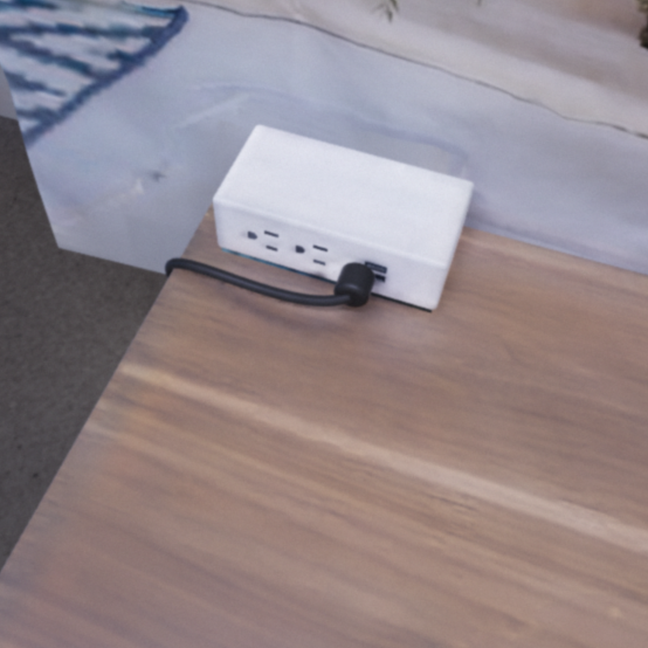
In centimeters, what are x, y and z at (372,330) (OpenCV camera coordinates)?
(2.9, 0.4, 44.2)

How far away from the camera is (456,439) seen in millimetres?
406

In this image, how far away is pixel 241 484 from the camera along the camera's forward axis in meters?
0.389

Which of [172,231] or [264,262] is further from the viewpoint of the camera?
[172,231]

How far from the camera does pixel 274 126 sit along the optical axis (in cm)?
52.0

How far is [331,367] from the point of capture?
0.428 m

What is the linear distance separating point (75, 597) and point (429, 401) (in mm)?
207

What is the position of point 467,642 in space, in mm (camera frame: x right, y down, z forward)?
(67, 149, 351)

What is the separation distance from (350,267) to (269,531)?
0.153 metres

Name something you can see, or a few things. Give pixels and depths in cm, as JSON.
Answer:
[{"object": "white power outlet box", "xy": [347, 211], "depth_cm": 42.8}]

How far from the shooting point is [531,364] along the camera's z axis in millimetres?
433

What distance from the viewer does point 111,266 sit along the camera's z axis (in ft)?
5.041

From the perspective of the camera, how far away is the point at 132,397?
16.29 inches

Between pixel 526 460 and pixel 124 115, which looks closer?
pixel 526 460

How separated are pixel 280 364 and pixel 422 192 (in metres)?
0.130

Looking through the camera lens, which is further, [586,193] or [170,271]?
[170,271]

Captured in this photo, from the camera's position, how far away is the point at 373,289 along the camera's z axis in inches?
17.59

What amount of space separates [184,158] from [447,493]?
0.331 meters
